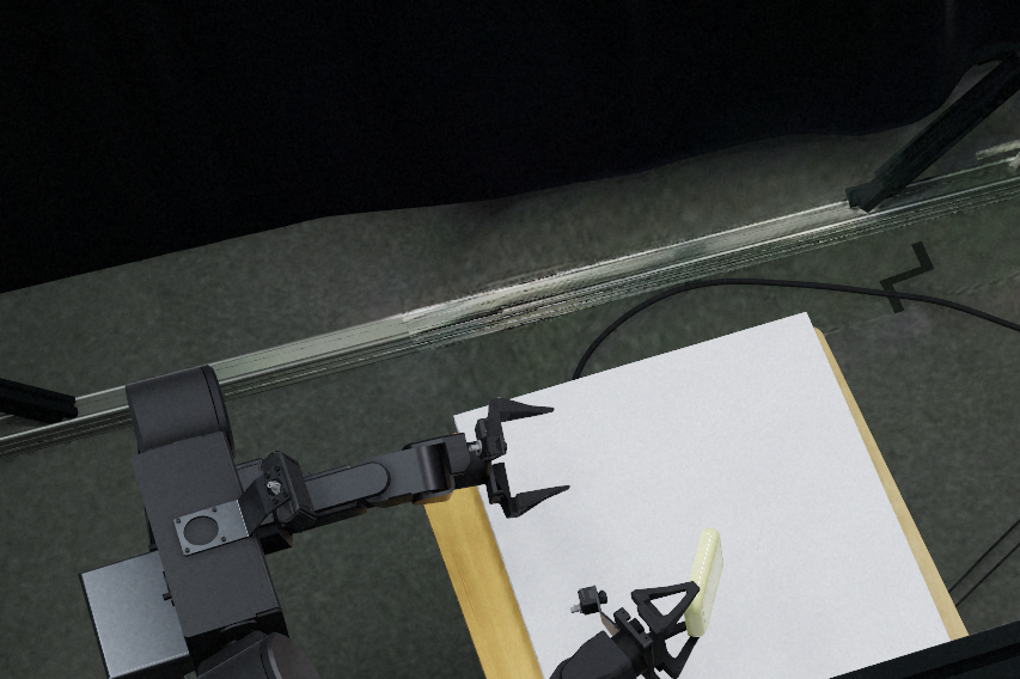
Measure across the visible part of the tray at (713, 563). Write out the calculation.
Actual size ≈ 13.0 cm
Opposite edges: (690, 635), (716, 531)
Apparent size = sqrt((716 - 690)^2 + (635 - 531)^2) = 107 px
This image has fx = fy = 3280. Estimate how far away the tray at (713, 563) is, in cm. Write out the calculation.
Distance = focal length * actual size / apparent size = 3280 * 13.0 / 107 = 398.5 cm
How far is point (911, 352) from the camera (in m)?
5.221
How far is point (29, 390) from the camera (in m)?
5.158
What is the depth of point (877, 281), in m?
5.308
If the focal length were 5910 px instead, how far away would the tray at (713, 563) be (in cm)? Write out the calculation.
Distance = focal length * actual size / apparent size = 5910 * 13.0 / 107 = 718.0 cm
